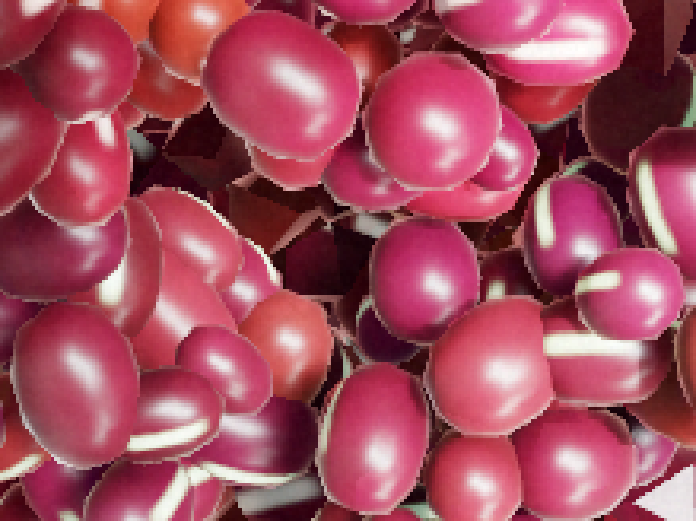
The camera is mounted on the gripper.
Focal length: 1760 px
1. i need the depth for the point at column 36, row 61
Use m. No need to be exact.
0.08 m.
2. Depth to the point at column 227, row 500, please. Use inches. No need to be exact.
5 in.
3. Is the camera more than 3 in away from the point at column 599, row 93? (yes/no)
Yes.
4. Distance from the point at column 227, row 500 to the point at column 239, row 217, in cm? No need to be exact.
2 cm.
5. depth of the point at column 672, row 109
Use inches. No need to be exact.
4 in.
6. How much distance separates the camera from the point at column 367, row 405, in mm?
95 mm.
